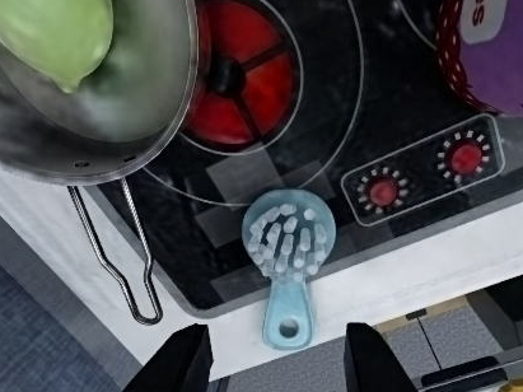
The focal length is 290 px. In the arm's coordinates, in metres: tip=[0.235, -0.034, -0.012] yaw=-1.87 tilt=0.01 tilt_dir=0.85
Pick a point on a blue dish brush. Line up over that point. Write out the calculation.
Blue dish brush: pixel (297, 220)
Going straight down, the gripper lands at: (283, 287)
Offset right in the picture ~ 0.006 m
Offset up in the picture ~ 0.041 m
Picture right, in the arm's axes = (cos(yaw), sin(yaw)) = (cos(-1.87), sin(-1.87)) = (-0.295, -0.956)
Picture up, in the arm's axes = (-sin(yaw), cos(yaw)) = (0.956, -0.295)
Move = offset right * picture right + offset up * picture up = 0.006 * (-0.295, -0.956) + 0.041 * (0.956, -0.295) = (0.037, -0.018) m
Goal = tip + move = (0.235, -0.034) + (0.037, -0.018) = (0.272, -0.052) m
Distance to move = sqrt(0.037**2 + (-0.018)**2) = 0.041 m
Lined up already (within 0.02 m)? 0.041 >= 0.02, so no
